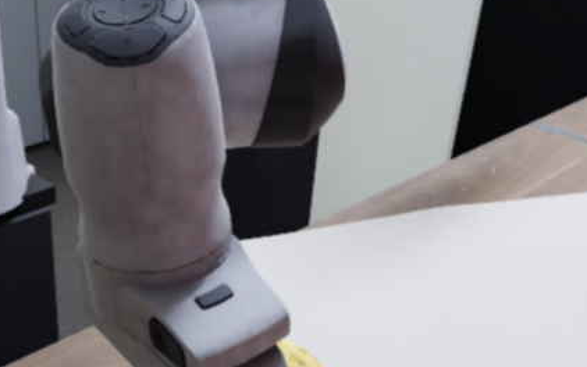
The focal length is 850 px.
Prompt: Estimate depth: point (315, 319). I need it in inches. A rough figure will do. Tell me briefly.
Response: Its depth is about 31 inches.

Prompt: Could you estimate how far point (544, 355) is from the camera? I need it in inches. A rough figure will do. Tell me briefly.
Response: Roughly 30 inches.

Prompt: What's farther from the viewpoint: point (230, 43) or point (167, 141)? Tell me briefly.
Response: The more distant is point (230, 43).

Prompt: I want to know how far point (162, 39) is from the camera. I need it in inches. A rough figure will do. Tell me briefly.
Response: 16 inches from the camera.

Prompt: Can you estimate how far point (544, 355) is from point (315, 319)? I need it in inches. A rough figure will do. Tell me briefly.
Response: Looks like 8 inches.

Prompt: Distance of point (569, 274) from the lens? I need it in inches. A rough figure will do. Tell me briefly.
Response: Close to 35 inches.

